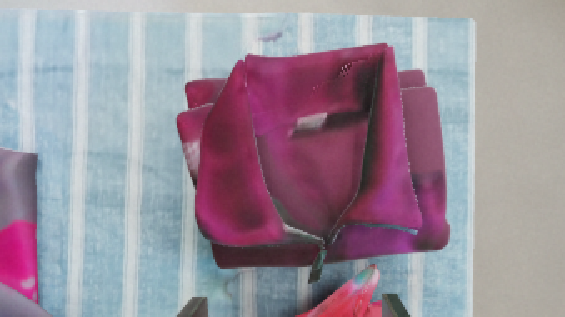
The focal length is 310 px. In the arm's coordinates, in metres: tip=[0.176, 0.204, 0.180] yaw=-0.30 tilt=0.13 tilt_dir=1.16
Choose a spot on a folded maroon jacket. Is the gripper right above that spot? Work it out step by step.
Folded maroon jacket: at (340, 140)
Spot straight below the gripper: (302, 246)
Gap right in the picture ≈ 0.039 m
Gap up in the picture ≈ 0.101 m
Picture right, in the arm's axes = (cos(yaw), sin(yaw)) = (cos(-0.30), sin(-0.30)) = (0.955, -0.296)
Picture up, in the arm's axes = (-sin(yaw), cos(yaw)) = (0.296, 0.955)
Move = gap right * picture right + gap up * picture up = 0.039 * (0.955, -0.296) + 0.101 * (0.296, 0.955) = (0.067, 0.085) m
New position = tip + move = (0.176, 0.204) + (0.067, 0.085) = (0.243, 0.289) m
Distance to move = sqrt(0.067^2 + 0.085^2) = 0.108 m
Lined up (within 0.02 m)? 0.108 >= 0.02, so no
